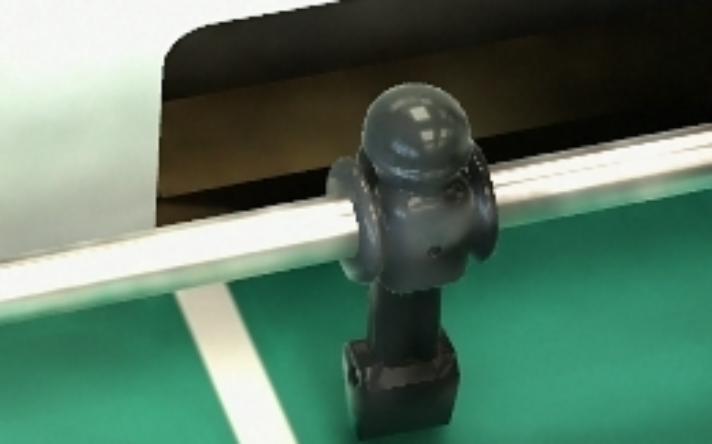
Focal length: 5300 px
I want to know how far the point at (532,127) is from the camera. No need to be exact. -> 5 ft.
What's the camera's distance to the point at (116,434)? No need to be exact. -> 4 ft.
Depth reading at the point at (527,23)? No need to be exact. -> 5 ft.
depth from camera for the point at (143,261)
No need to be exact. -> 4 ft.
